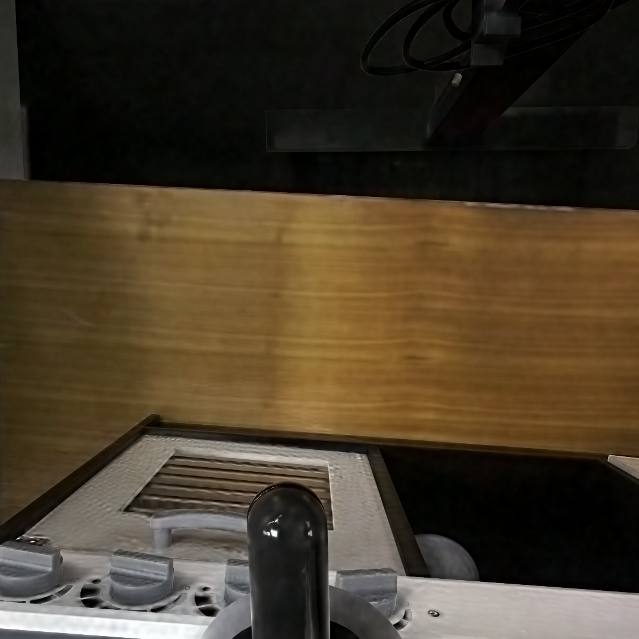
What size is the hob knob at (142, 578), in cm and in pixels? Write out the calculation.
Real size ≈ 3.9 cm
Edges: (109, 575), (173, 582)
Size in the image = √((173 - 109)² + (582 - 575)²) = 64 px
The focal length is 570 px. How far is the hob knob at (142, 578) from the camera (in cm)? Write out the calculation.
Distance from the camera = focal length · real size / size in the image = 570 · 3.9 / 64 = 34.7 cm
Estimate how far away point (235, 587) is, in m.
0.35
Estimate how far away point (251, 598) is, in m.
0.20
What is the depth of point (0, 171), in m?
1.01
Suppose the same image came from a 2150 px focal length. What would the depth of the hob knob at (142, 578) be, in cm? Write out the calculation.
Distance from the camera = focal length · real size / size in the image = 2150 · 3.9 / 64 = 131.0 cm
